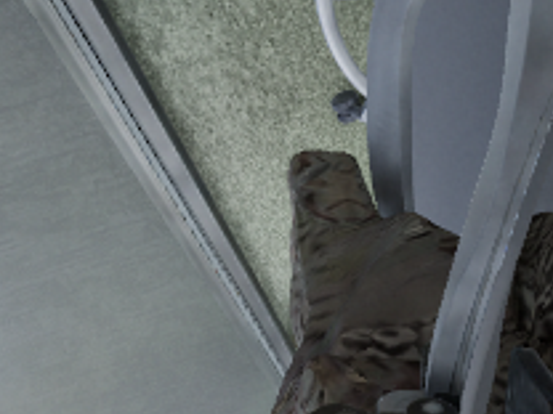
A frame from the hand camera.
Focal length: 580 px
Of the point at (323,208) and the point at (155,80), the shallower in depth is the point at (323,208).
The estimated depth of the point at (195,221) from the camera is 142 centimetres.
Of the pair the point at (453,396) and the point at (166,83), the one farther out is the point at (166,83).
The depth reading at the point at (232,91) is 131 centimetres.
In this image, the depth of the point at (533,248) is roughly 26 centimetres.
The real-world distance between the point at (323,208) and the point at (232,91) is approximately 98 centimetres.
